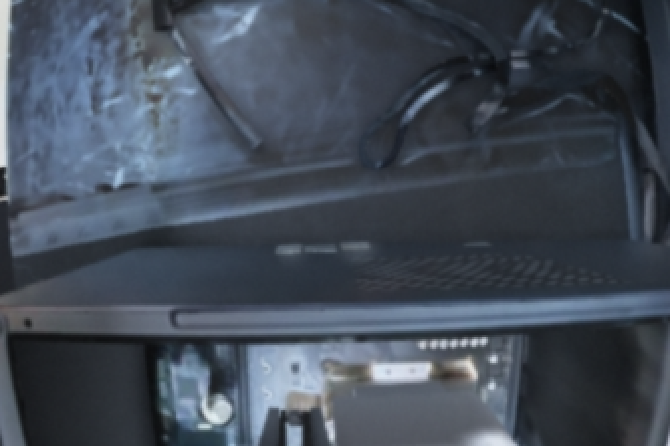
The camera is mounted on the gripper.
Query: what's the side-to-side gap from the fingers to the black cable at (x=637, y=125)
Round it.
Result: 0.25m right
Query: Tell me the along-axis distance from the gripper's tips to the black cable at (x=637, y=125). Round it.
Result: 0.16m
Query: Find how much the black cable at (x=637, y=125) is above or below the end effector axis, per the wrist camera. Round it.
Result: 0.14m up
